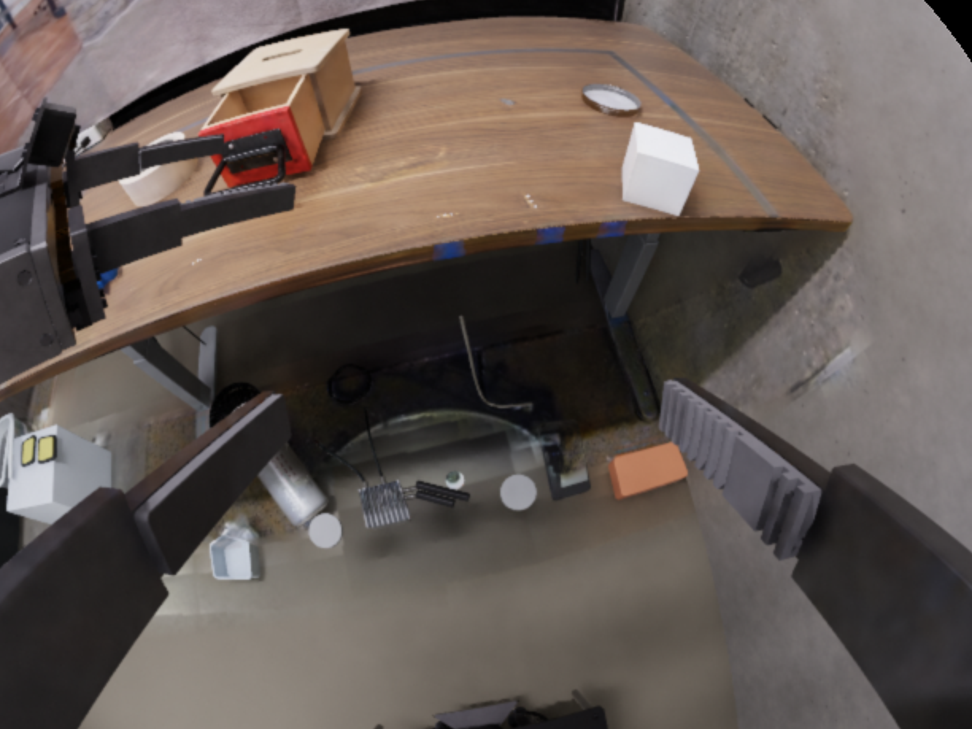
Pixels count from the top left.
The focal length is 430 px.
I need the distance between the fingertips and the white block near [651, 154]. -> 376 millimetres
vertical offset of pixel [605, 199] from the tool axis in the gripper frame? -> up: 104 millimetres
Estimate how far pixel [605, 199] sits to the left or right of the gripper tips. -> right: 142 millimetres
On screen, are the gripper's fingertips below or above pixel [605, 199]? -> below
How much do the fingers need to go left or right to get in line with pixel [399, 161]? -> left: 80 millimetres
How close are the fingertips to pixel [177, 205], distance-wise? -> 139 millimetres
